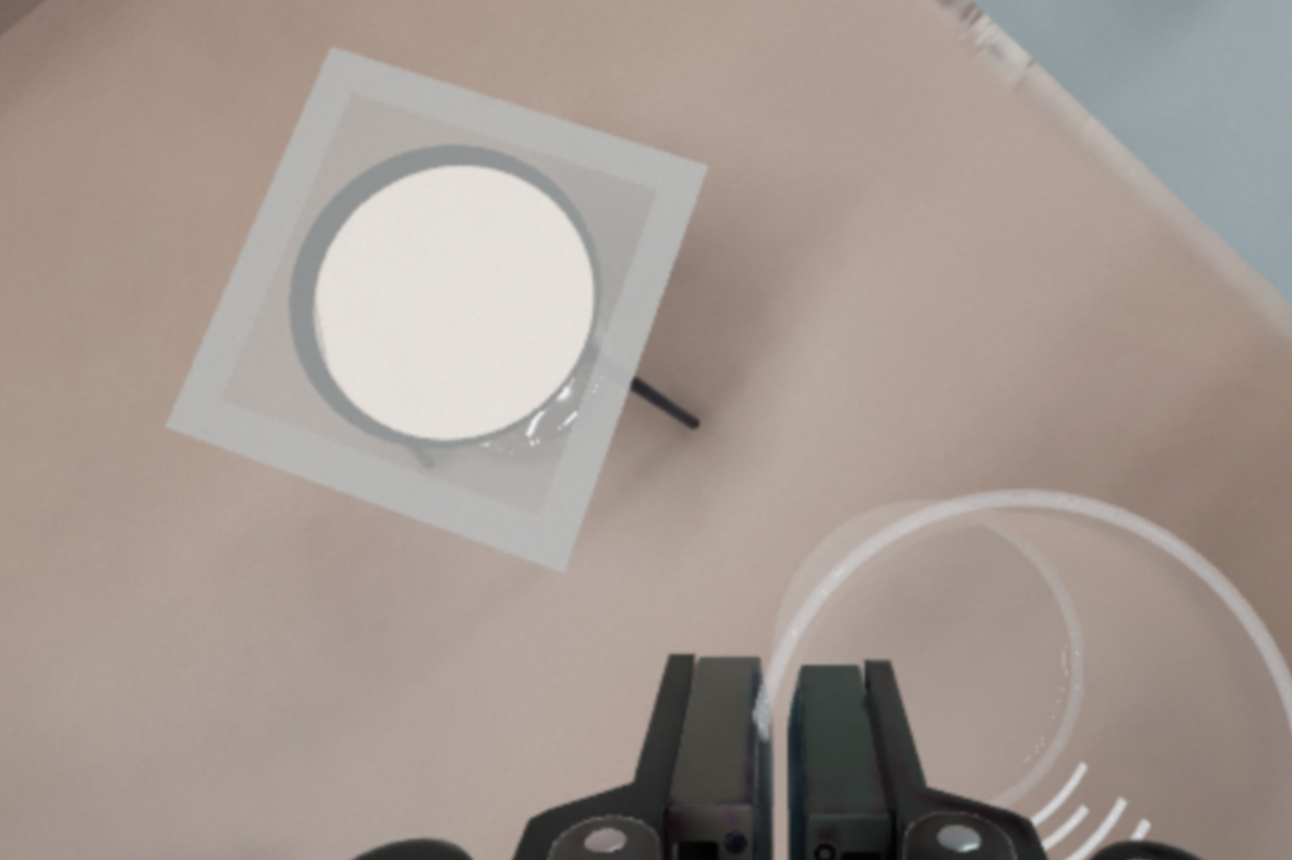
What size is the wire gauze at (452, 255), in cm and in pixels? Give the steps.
Actual span ≈ 12.7 cm
Edge pixels: (364, 499), (509, 102)
Apparent span = √((509 - 364)² + (499 - 102)²) = 423 px
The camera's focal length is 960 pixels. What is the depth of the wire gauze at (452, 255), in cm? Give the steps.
Depth = focal length × actual span / apparent span = 960 × 12.7 / 423 = 28.8 cm
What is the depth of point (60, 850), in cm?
37.9
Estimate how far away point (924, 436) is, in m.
0.406
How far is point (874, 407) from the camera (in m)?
0.408
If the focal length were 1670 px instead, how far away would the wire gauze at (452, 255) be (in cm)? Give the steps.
Depth = focal length × actual span / apparent span = 1670 × 12.7 / 423 = 50.1 cm
